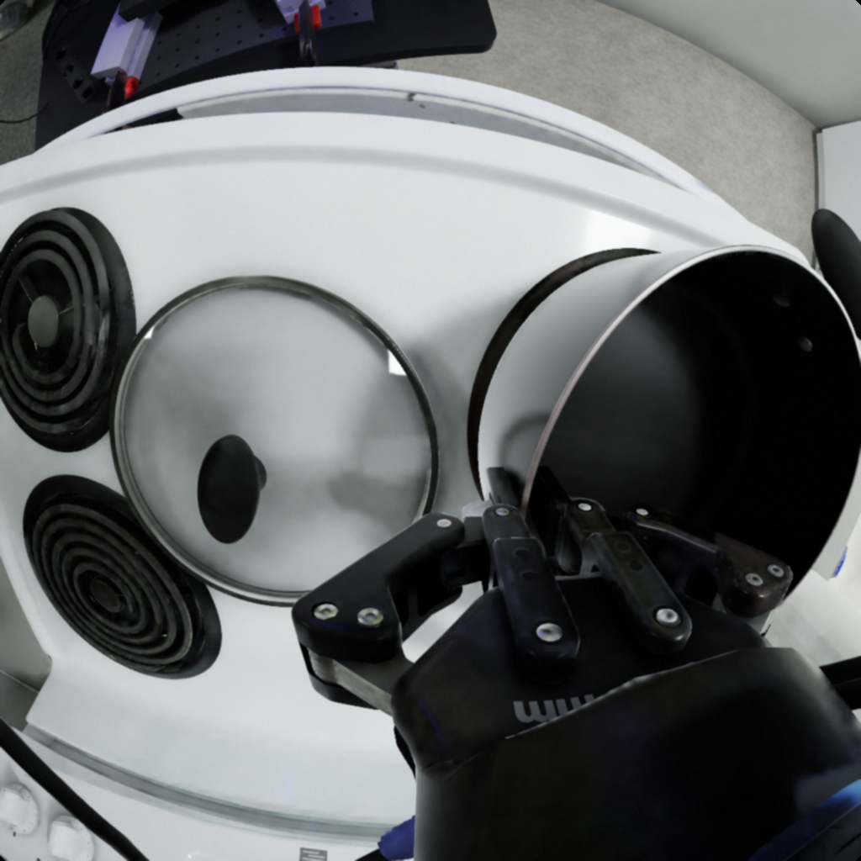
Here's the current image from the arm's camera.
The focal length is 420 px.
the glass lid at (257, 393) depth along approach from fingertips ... 0.06 m
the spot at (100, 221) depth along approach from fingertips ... 0.07 m
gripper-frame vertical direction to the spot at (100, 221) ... up
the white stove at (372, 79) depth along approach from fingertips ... 0.14 m
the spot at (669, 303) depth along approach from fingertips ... 0.08 m
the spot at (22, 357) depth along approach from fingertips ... 0.06 m
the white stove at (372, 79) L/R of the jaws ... left
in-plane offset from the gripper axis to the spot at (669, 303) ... 0.11 m right, 0.08 m up
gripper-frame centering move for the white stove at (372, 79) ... 0.08 m left, 0.25 m up
